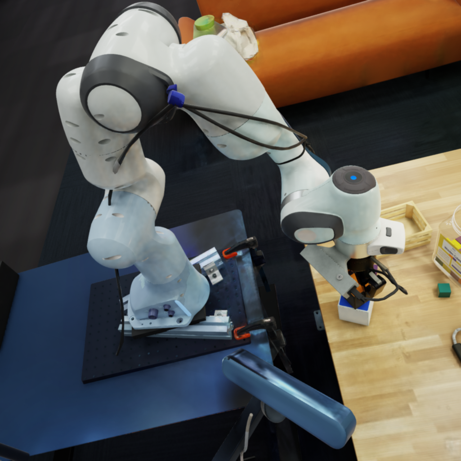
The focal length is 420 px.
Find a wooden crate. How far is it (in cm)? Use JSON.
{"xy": [411, 221], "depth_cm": 115.2}
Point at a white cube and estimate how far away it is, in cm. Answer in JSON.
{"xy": [345, 309], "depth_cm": 97.8}
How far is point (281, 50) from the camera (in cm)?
242.9
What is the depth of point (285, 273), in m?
2.010
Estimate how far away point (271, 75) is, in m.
2.406
